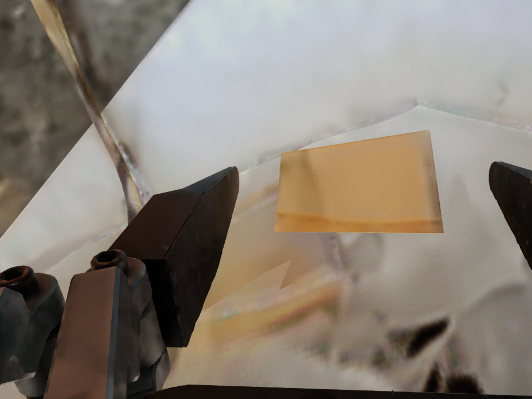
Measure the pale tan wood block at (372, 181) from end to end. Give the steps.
Physical size ≈ 4.9 cm
Opposite edges: (278, 181), (436, 181)
Size in pixels = 436 − 278 = 158 px
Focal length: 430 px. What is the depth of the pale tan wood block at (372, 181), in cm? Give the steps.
Depth = focal length × physical size / size in pixels = 430 × 4.9 / 158 = 13.3 cm
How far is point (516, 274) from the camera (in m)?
0.126
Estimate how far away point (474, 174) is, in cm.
14.2
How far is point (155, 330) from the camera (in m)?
0.071
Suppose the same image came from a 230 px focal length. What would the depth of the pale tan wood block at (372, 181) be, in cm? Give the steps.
Depth = focal length × physical size / size in pixels = 230 × 4.9 / 158 = 7.1 cm
